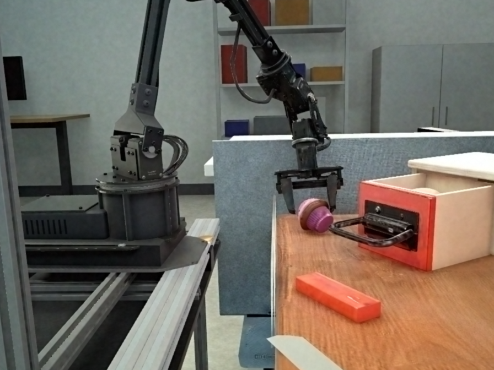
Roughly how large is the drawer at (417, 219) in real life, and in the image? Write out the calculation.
Physical size ≈ 15.8 cm
Edges: (358, 210), (491, 232)
Size in the image = √((491 - 358)² + (232 - 210)²) = 135 px
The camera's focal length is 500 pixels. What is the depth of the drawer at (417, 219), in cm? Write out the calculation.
Distance from the camera = focal length · physical size / size in the image = 500 · 15.8 / 135 = 58.5 cm
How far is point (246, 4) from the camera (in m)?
0.664
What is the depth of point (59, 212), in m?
0.602
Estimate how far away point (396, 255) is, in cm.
59.3
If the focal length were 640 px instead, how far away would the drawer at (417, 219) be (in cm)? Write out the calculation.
Distance from the camera = focal length · physical size / size in the image = 640 · 15.8 / 135 = 74.9 cm
